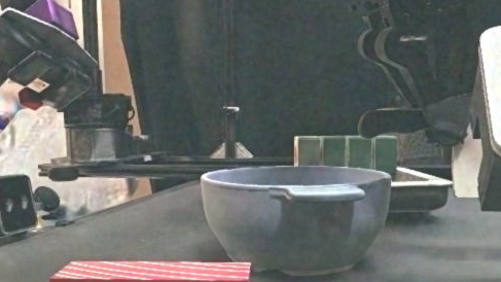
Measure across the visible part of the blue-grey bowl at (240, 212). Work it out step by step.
Real size ≈ 10.3 cm
Opposite edges: (208, 220), (385, 220)
Size in pixels = 385 − 208 = 177 px
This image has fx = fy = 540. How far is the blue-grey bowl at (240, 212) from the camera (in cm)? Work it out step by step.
Distance = focal length × real size / size in pixels = 540 × 10.3 / 177 = 31.4 cm
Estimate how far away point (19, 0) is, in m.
0.58
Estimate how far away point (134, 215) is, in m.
0.52
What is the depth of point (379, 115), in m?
0.32
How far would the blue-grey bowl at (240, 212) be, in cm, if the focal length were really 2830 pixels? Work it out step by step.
Distance = focal length × real size / size in pixels = 2830 × 10.3 / 177 = 164.7 cm
